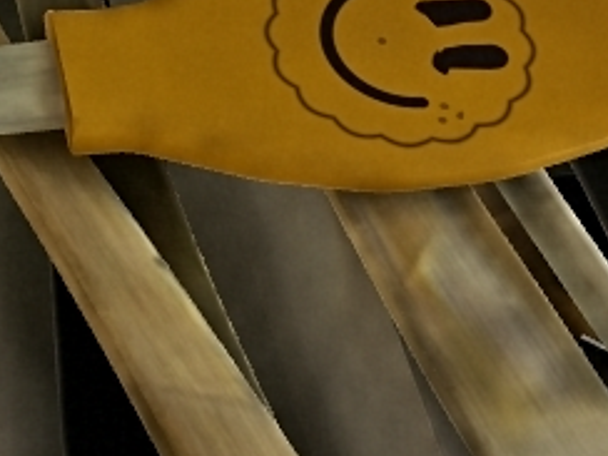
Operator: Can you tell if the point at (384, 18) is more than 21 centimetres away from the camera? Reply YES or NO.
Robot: YES
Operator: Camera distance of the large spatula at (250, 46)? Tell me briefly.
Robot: It's about 41.1 centimetres away.
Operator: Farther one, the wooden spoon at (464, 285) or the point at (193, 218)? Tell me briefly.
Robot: The point at (193, 218).
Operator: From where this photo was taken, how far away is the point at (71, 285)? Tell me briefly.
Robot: Maybe 38.6 centimetres.
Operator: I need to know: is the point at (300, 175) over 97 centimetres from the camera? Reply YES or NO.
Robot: NO
